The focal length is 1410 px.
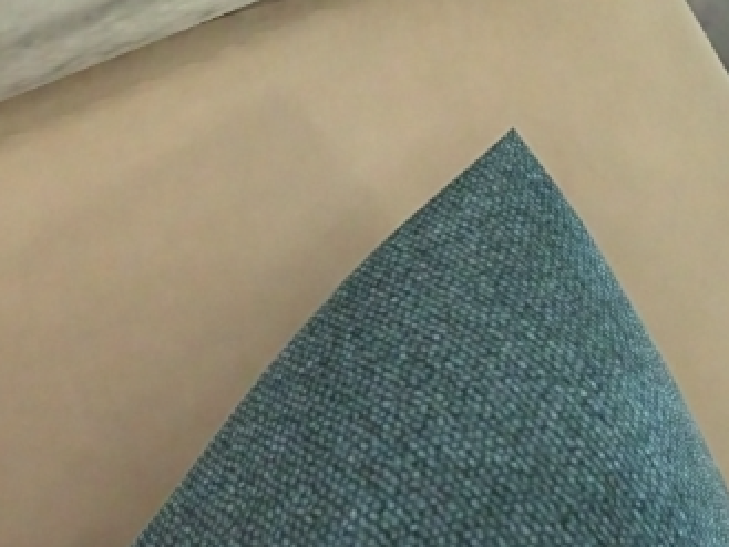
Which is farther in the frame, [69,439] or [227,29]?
[227,29]

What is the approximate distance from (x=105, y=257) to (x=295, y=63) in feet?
0.193

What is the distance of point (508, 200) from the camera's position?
0.228 meters

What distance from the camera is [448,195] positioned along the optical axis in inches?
9.04

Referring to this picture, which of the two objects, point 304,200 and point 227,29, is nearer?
point 304,200

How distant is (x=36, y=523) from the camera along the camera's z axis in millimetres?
265

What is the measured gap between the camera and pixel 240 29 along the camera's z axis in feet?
1.015

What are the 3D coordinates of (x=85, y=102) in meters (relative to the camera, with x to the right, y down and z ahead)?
(-0.059, -0.036, 0.304)

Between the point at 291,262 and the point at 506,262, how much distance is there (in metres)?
0.073

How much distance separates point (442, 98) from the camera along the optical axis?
0.297m

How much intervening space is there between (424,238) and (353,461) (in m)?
0.048

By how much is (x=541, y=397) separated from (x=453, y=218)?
0.137ft

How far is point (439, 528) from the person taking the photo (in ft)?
0.579

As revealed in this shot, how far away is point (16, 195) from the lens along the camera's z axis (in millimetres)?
293

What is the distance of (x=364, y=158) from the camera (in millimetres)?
289

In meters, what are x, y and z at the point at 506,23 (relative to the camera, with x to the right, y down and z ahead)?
(0.031, -0.055, 0.310)

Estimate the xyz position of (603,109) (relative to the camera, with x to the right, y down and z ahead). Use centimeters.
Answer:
(5.2, -3.5, 30.4)

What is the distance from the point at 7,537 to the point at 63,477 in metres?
0.015

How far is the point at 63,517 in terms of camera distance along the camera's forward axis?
26.5 centimetres

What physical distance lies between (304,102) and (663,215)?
0.259ft

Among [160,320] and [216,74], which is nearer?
[160,320]
